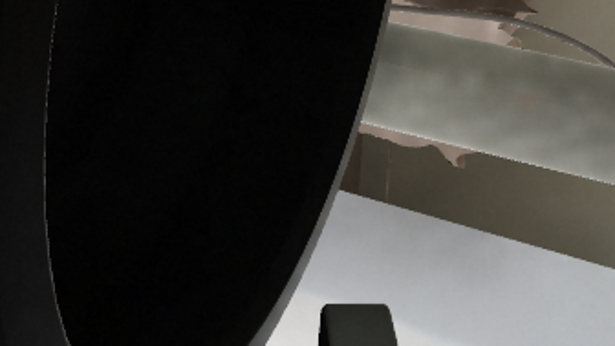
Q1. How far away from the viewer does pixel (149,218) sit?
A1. 0.265 metres, roughly.

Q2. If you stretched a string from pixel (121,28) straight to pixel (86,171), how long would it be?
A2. 0.035 metres or so.

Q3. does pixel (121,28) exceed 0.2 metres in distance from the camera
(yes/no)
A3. yes

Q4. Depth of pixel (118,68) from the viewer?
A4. Close to 0.276 metres.

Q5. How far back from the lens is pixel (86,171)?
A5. About 0.267 metres from the camera.

